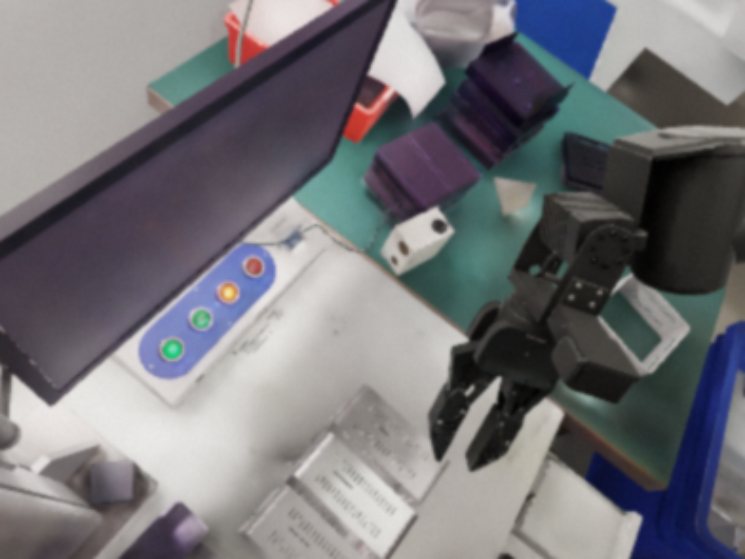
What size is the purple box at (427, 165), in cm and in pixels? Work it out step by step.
True span ≈ 12.7 cm
Opposite edges: (403, 137), (453, 197)
Span in pixels = sqrt((453 - 403)^2 + (197 - 137)^2) = 78 px
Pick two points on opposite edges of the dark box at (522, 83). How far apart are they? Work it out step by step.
True span ≈ 15.7 cm
Opposite edges: (482, 48), (551, 109)
Span in pixels = sqrt((551 - 482)^2 + (109 - 48)^2) = 92 px
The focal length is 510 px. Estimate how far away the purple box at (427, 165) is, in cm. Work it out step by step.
Depth = focal length * true span / span in pixels = 510 * 12.7 / 78 = 83.0 cm
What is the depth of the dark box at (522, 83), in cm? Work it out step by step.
Depth = focal length * true span / span in pixels = 510 * 15.7 / 92 = 87.0 cm
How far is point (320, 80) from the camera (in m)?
0.466
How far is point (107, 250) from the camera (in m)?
0.361
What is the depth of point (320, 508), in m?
0.632
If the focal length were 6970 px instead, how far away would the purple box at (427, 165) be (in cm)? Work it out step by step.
Depth = focal length * true span / span in pixels = 6970 * 12.7 / 78 = 1134.9 cm
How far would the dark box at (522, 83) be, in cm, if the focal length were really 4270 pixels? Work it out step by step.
Depth = focal length * true span / span in pixels = 4270 * 15.7 / 92 = 728.7 cm
